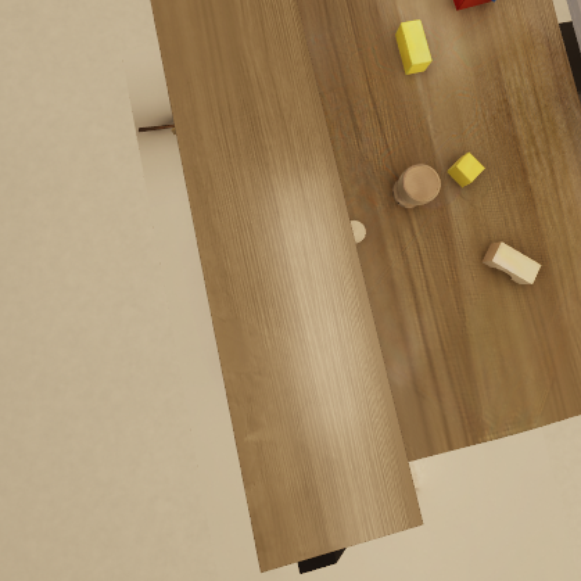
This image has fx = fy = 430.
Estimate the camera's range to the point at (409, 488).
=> 0.443 m
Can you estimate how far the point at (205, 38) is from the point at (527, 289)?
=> 0.507 m
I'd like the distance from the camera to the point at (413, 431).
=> 0.575 m
